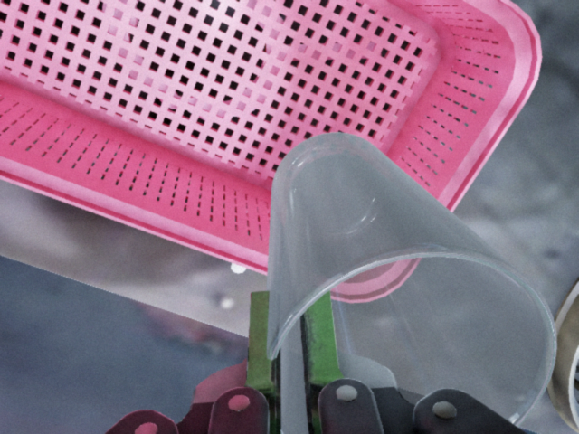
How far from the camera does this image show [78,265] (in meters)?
0.283

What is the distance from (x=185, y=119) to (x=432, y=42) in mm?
118

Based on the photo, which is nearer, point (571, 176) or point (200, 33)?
point (200, 33)

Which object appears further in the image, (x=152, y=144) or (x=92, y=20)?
(x=152, y=144)

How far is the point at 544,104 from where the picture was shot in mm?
269

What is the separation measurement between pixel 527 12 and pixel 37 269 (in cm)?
77.2

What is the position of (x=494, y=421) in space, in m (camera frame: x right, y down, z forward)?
(0.039, 0.039, 0.104)

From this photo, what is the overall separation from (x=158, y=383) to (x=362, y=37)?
2.728 feet

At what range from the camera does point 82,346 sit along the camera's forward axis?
893 millimetres

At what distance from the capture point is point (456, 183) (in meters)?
0.227

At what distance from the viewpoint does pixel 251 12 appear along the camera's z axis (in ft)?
0.763

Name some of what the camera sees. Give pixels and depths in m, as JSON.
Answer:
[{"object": "pink plastic basket", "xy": [460, 16], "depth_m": 0.218}]

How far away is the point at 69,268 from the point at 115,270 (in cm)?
2.3

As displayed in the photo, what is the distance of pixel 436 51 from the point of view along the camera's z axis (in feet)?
0.819

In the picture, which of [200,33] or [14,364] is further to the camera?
[14,364]

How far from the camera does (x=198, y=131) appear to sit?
25.7 cm

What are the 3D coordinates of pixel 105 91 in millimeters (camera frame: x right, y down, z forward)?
(-82, -56, 244)

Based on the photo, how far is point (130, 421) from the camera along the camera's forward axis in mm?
111
